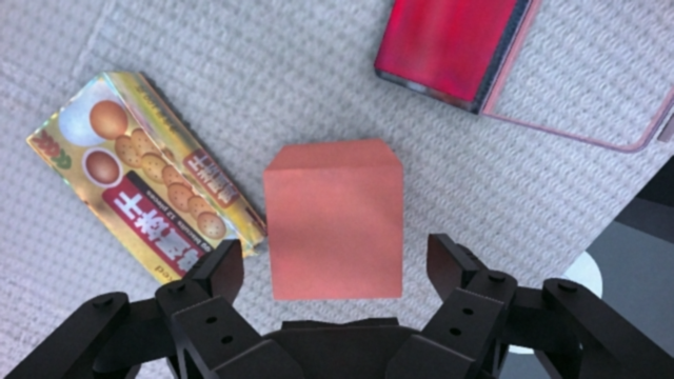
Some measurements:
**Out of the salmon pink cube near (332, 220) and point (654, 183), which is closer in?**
salmon pink cube near (332, 220)

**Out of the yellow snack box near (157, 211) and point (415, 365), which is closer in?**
point (415, 365)

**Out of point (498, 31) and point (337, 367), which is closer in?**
point (337, 367)

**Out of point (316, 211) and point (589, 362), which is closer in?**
point (589, 362)

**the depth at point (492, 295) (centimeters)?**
9.1

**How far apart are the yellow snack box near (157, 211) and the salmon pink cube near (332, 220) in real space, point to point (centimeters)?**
12.9

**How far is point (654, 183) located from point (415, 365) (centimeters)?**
46.4

